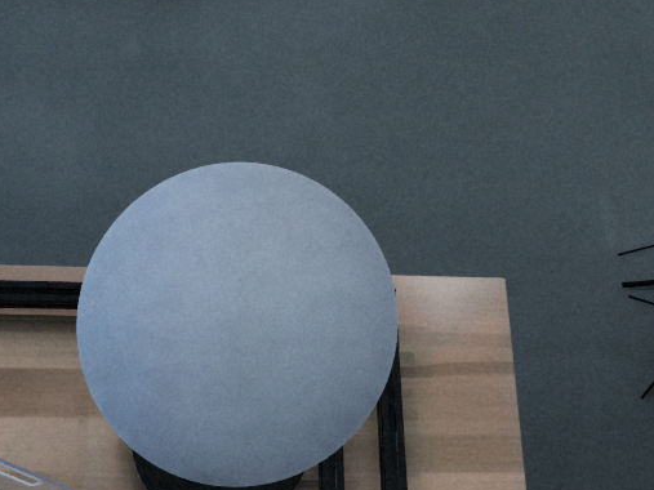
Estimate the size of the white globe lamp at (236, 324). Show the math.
True span ~ 18.1 cm
Edges: (121, 438), (353, 210)
Apparent span = sqrt((353 - 121)**2 + (438 - 210)**2) = 325 px
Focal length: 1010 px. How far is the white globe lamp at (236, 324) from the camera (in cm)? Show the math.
Distance from the camera = focal length * true span / apparent span = 1010 * 18.1 / 325 = 56.2 cm
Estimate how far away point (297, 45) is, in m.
2.007
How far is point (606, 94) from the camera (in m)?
2.043
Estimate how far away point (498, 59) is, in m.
2.052
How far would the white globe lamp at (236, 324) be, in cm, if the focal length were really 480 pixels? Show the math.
Distance from the camera = focal length * true span / apparent span = 480 * 18.1 / 325 = 26.7 cm
